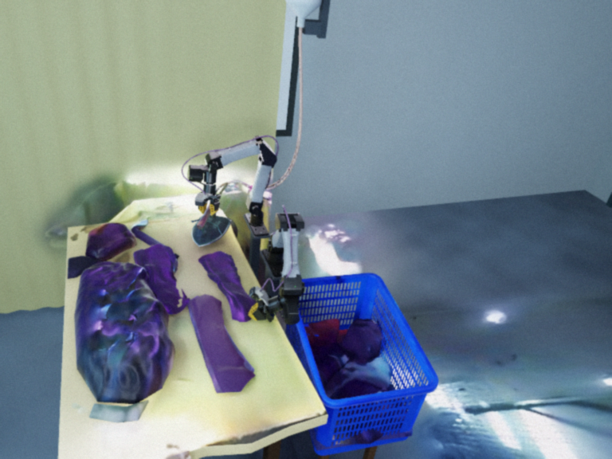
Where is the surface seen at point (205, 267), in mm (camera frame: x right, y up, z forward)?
(-437, -164, 2180)

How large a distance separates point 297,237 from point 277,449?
2.415ft

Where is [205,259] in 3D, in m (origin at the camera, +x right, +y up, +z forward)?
(-0.442, -0.132, 2.223)

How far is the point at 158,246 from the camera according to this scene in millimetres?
2233

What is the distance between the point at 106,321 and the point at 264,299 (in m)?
0.553

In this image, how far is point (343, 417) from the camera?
174.6 cm

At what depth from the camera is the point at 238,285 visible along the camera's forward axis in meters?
2.083

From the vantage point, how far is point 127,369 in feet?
5.211

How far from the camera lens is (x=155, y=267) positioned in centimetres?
208.9

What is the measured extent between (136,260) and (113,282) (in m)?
0.249

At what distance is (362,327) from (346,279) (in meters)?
0.228

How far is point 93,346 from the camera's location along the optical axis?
1.632 meters

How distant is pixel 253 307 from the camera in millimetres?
1946

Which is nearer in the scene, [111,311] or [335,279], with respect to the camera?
[111,311]

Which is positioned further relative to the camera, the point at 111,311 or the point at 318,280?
the point at 318,280

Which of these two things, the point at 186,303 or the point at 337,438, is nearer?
the point at 337,438

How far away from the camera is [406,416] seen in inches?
72.76
